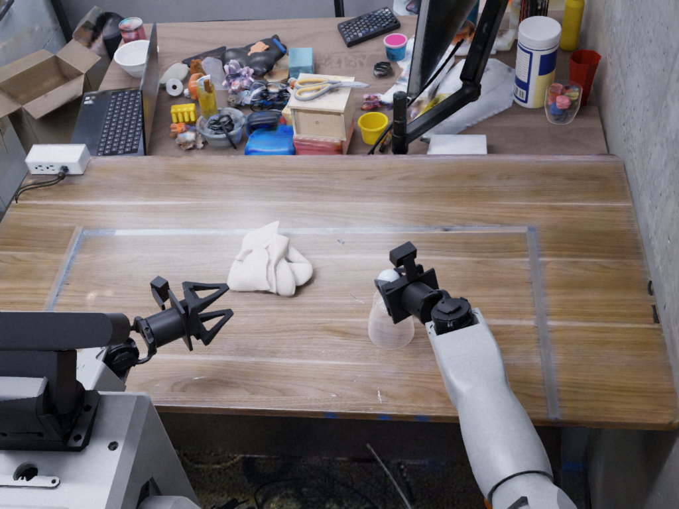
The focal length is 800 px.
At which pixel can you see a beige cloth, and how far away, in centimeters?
(259, 268), 169.1 centimeters

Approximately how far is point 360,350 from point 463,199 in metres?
0.483

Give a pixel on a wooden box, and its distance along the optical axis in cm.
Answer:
(314, 117), 202.8 cm

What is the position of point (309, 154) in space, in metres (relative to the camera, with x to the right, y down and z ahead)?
(-0.079, -0.264, 2.104)

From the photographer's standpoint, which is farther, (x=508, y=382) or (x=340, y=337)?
(x=340, y=337)

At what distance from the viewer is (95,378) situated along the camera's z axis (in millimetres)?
1299

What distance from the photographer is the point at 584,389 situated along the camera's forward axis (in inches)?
58.43

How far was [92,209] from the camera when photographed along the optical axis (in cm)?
193.6

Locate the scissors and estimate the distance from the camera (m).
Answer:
(337, 84), 2.023 m

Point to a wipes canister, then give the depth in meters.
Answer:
(536, 42), 2.046 meters

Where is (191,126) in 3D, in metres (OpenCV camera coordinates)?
(-0.421, -0.364, 2.272)

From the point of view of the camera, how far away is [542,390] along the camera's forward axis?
4.890ft

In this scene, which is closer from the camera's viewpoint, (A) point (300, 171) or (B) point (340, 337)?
(B) point (340, 337)

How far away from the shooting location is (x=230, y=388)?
1.549 meters

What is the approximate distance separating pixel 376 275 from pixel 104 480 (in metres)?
1.057

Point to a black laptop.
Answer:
(102, 120)

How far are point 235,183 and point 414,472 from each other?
1.015m

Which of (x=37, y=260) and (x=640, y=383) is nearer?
(x=640, y=383)

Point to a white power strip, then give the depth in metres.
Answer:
(60,154), 2.016 metres

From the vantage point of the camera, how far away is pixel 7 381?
70.4 cm

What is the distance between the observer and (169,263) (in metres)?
1.791

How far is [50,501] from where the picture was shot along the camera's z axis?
70.3 centimetres

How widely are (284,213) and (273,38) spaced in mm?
851
